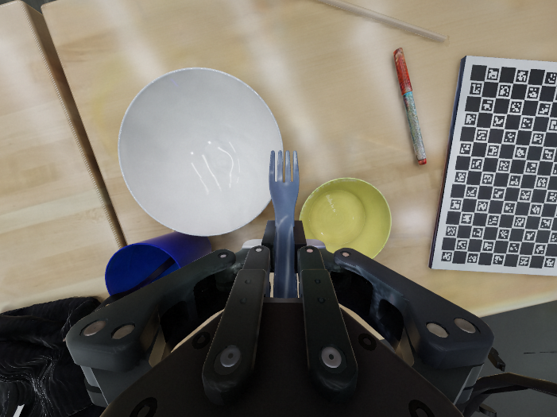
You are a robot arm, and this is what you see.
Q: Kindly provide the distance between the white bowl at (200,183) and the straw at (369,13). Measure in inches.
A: Roughly 13 inches.
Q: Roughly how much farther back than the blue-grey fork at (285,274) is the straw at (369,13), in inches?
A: Roughly 4 inches.
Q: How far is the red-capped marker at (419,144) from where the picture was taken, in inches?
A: Roughly 10 inches.
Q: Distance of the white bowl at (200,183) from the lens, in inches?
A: Roughly 10 inches.
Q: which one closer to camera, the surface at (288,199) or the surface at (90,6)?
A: The surface at (288,199).
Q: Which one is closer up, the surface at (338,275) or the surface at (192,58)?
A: The surface at (338,275).
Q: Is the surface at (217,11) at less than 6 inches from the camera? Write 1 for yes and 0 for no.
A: 0
